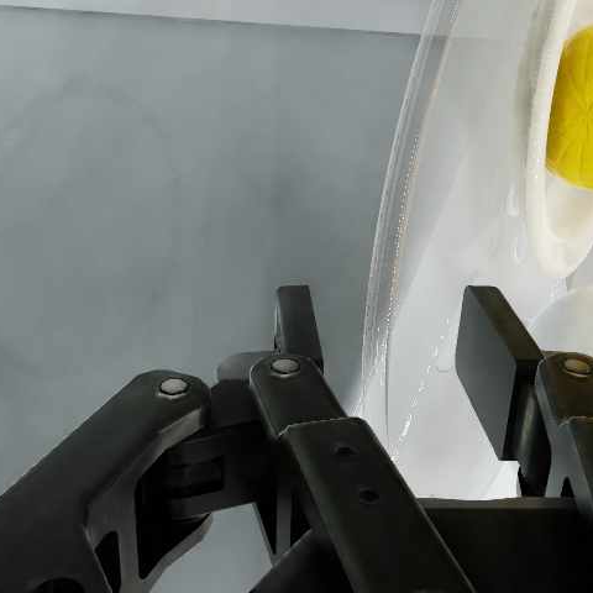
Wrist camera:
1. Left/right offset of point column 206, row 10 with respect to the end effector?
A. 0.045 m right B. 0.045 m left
B. 0.045 m left
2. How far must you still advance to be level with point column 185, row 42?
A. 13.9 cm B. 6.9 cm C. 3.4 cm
A. 13.9 cm
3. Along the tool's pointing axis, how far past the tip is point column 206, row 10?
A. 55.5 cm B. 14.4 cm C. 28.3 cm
B. 14.4 cm
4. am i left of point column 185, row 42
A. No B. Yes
A. No
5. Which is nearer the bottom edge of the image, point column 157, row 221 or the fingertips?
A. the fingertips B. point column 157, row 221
A. the fingertips
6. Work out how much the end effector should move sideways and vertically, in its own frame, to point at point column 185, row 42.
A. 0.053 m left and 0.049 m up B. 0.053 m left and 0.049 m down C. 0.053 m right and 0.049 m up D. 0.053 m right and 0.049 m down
A. 0.053 m left and 0.049 m up
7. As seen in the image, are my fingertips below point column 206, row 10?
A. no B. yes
B. yes
